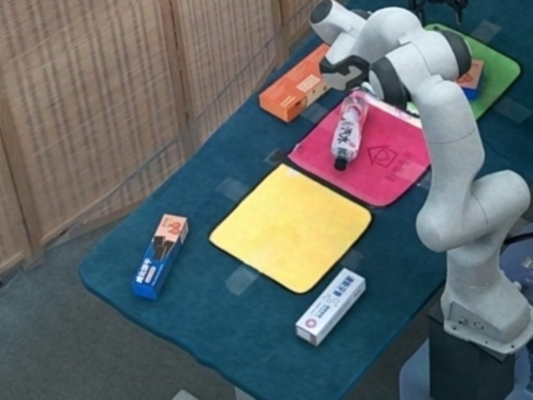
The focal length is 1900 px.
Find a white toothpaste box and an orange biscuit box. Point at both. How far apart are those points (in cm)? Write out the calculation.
White toothpaste box: pixel (349, 288), depth ≈ 428.2 cm
Orange biscuit box: pixel (286, 94), depth ≈ 470.5 cm
Difference in the image plane ≈ 44.8 cm
Depth difference = 470.5 - 428.2 = 42.3 cm
Total distance = √(difference in the image plane² + depth difference²) = √(44.8² + 42.3²) = 61.6 cm
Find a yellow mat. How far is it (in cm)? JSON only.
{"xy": [304, 214], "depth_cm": 449.1}
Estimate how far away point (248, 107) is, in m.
4.749
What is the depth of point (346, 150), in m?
4.539
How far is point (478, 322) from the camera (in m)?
4.158
